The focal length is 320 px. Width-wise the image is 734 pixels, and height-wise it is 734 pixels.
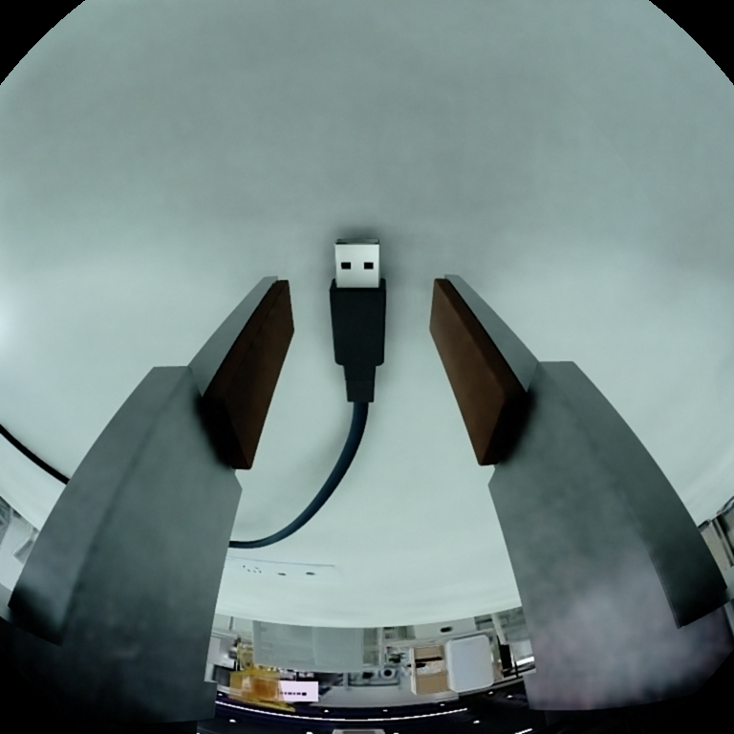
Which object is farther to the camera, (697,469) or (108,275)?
(697,469)

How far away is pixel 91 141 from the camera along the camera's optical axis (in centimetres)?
5.5

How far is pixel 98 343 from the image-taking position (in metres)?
0.10

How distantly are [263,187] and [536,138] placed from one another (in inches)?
3.08

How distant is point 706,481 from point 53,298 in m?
0.71

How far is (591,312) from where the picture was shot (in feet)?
0.33

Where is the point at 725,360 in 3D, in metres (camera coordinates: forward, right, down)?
(0.117, 0.245, -0.004)

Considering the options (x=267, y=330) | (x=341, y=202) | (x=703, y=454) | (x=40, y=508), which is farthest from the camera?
(x=40, y=508)

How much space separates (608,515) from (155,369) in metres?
0.05

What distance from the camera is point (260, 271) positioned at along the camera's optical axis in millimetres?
90

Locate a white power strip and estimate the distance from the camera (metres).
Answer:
(252, 565), 0.254 metres

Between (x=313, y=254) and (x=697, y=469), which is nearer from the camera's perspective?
(x=313, y=254)

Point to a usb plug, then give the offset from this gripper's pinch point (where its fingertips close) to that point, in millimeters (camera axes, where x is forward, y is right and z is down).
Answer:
[362, 340], offset (13, 0, 8)

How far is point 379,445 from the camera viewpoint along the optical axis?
0.14 metres

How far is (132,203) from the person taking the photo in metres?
0.07

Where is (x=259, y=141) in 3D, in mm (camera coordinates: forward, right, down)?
(66, -28, -59)

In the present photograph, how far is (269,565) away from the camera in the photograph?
0.823ft

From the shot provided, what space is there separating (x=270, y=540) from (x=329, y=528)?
4.3 centimetres

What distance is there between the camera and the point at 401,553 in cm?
23.4

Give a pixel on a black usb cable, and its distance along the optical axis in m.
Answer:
(353, 442), 0.126 m
